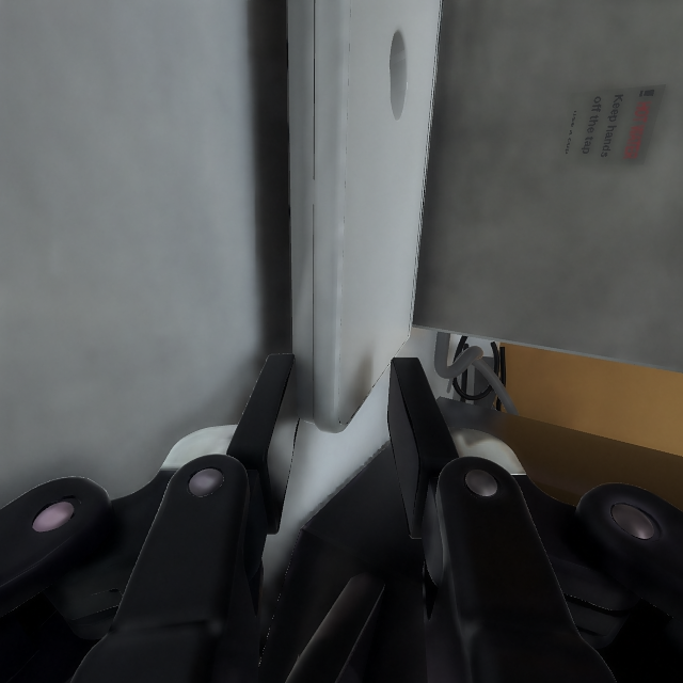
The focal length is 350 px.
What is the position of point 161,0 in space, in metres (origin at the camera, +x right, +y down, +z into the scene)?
(-0.033, -0.063, 0.066)

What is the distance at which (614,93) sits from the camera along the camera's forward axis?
0.12 metres

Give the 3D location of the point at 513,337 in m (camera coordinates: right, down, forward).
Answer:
(0.077, -0.002, 0.158)

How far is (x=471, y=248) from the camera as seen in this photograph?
0.518ft

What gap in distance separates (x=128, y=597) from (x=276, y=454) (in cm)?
3.3

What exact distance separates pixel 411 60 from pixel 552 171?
0.07 meters

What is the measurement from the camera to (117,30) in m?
0.06

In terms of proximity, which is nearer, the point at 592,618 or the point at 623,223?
the point at 592,618

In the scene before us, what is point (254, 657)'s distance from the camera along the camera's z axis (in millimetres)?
50

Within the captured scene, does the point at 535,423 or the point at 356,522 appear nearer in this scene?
the point at 356,522

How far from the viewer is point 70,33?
0.179 feet

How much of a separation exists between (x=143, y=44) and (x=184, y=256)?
0.04 m

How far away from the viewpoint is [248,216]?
0.10 metres

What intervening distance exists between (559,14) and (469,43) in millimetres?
31

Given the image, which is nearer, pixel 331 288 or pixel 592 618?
pixel 592 618

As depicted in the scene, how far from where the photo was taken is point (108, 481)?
7.3cm

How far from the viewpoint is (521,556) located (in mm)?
42

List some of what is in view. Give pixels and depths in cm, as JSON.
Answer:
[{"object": "grey rectangular slab", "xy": [379, 134], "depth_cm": 8.7}]
